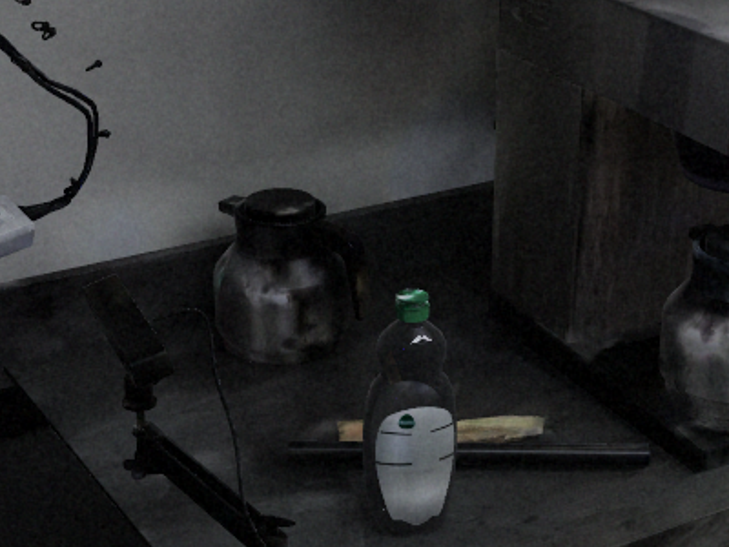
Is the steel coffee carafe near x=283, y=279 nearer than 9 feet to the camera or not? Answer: yes
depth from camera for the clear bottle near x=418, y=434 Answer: About 4.9 feet from the camera.
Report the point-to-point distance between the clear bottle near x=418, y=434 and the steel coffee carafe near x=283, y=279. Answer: Around 1.3 feet, point to point.
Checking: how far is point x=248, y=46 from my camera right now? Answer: Depth: 6.2 feet.
